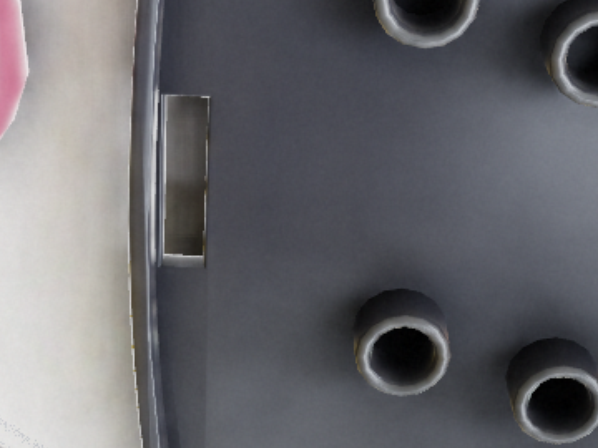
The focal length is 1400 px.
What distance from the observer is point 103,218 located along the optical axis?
0.323 feet

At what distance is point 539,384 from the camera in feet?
0.308

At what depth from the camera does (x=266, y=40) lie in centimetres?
8.7

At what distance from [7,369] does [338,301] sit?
27mm

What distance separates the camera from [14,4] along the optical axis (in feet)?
0.275

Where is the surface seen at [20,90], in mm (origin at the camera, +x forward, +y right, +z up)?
(86, -17, 8)

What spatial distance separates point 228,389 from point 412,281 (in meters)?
0.015

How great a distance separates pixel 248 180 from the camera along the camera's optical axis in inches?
3.59

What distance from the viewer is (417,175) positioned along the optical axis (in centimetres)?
9.1

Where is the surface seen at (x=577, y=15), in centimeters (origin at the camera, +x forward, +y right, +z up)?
(8.3, 1.7, 1.2)

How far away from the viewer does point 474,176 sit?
0.299 feet

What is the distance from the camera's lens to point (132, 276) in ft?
0.299

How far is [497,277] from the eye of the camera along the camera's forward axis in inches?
3.72

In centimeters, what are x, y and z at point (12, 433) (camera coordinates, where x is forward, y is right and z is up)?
(10.7, -2.2, -1.6)

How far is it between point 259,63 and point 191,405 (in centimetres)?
2.6
